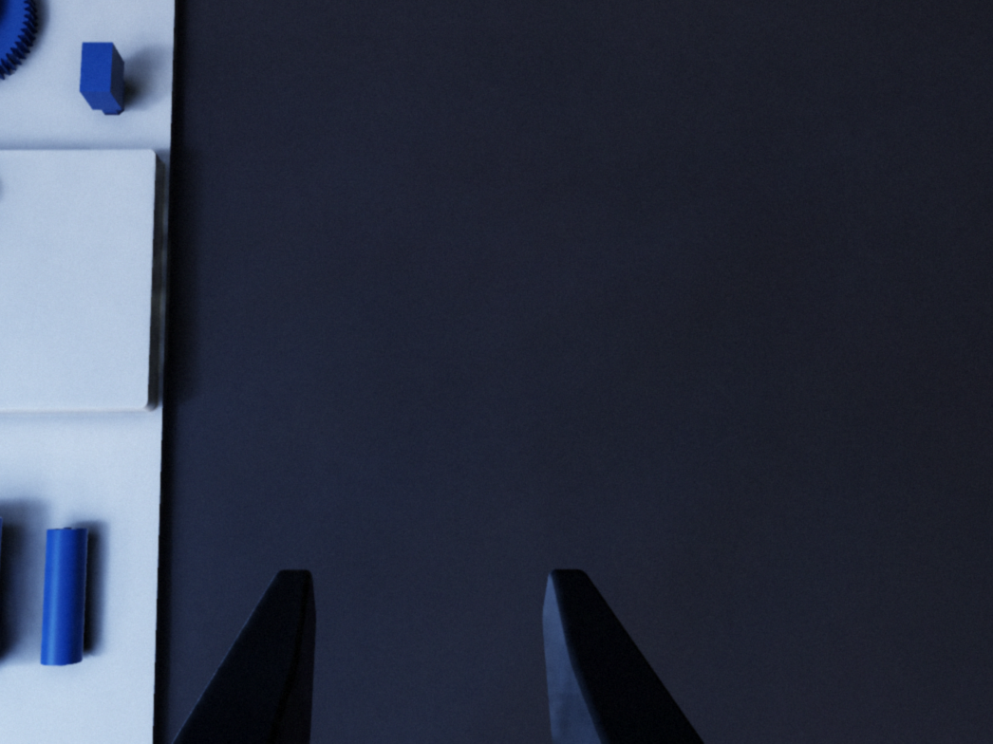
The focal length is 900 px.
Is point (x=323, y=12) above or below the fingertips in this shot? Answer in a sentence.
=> Point (x=323, y=12) appears above the fingertips in the shot.
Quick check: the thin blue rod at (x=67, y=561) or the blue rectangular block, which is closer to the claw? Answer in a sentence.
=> Between the blue rectangular block and the thin blue rod at (x=67, y=561), the end-of-arm tool is nearest to the thin blue rod.
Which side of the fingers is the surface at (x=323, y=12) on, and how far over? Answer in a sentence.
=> The left/right displacement of the surface at (x=323, y=12) relative to the tool tip is 3.8 cm left.
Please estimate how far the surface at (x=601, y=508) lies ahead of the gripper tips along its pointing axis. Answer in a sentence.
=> Ignoring sideways offset, the surface at (x=601, y=508) is ahead of the fingertips along the approach axis by 17.8 cm.
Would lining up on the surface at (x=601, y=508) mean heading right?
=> yes
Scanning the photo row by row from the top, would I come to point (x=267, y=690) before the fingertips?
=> No.
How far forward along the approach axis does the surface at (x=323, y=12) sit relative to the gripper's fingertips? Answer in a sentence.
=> The surface at (x=323, y=12) lies ahead of the gripper tips, along the gripper axis, by 33.7 cm.
